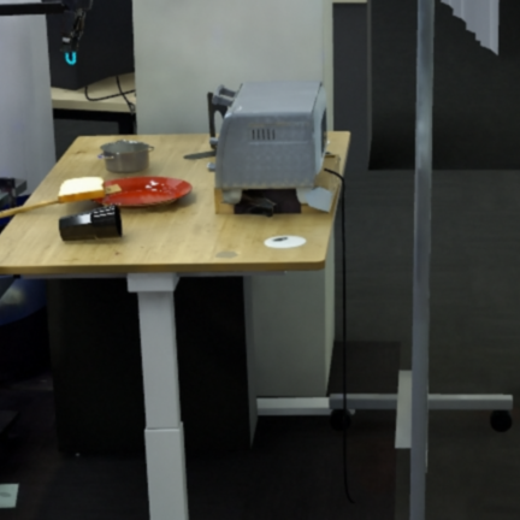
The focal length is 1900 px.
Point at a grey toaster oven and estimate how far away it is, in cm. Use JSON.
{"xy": [279, 119], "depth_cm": 425.6}
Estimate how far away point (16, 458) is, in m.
5.072
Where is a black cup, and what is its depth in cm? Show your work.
Position in the image: (87, 228)
Opposite edges: (59, 228), (121, 220)
Apparent size = sqrt((121 - 59)^2 + (228 - 220)^2) = 63 px
Real size: about 14.3 cm
Depth = focal length * real size / apparent size = 1900 * 14.3 / 63 = 431.3 cm
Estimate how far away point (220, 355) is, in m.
4.976
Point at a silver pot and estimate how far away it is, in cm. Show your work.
Position in the image: (136, 160)
Opposite edges: (98, 157), (148, 157)
Apparent size = 148 - 98 = 50 px
Real size: about 12.7 cm
Depth = focal length * real size / apparent size = 1900 * 12.7 / 50 = 482.6 cm
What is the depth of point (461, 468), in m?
4.956
